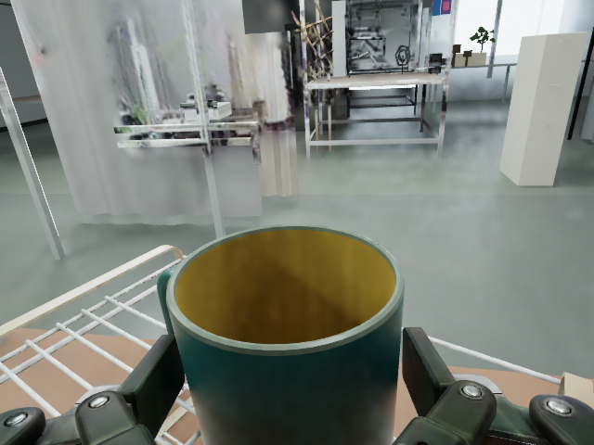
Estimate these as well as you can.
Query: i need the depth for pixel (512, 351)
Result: 138.7 cm
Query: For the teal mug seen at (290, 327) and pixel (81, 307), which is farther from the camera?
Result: pixel (81, 307)
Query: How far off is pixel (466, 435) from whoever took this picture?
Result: 8.4 cm
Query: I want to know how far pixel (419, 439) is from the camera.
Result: 7.8 cm
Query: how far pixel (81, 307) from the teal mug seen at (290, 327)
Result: 194.6 cm
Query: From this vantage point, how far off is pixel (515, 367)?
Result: 20.3 cm
